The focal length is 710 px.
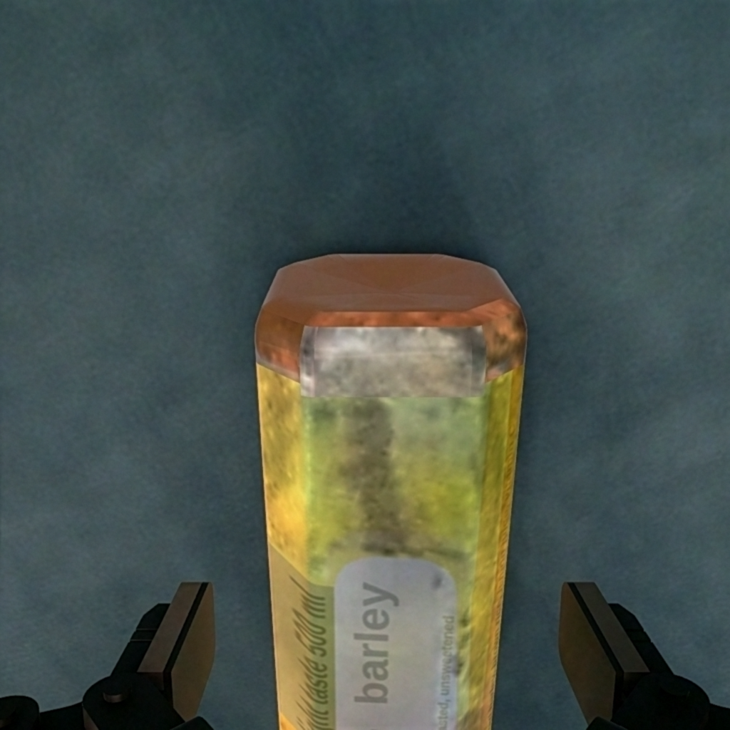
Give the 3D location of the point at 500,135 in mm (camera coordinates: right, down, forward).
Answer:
(36, -61, 188)

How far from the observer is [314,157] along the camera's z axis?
0.624 ft

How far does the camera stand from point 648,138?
0.618 feet

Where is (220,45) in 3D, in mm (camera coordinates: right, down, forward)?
(-37, -81, 180)

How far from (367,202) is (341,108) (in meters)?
0.025

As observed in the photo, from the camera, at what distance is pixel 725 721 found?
0.128m

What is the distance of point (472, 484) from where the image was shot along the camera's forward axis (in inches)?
6.17

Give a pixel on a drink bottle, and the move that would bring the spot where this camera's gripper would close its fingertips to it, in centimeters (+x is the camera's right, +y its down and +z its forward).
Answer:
(365,455), offset (-0.5, -4.1, -2.6)

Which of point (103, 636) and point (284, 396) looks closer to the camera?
point (284, 396)

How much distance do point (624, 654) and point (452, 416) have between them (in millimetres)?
58

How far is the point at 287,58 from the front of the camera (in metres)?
0.181

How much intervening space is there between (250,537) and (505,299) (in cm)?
12.9

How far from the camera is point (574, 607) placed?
0.531ft

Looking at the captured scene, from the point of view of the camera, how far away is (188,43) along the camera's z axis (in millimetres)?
180

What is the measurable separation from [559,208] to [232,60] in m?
0.096

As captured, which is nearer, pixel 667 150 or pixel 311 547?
pixel 311 547

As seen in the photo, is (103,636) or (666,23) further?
(103,636)

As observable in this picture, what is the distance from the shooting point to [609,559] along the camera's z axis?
0.789ft
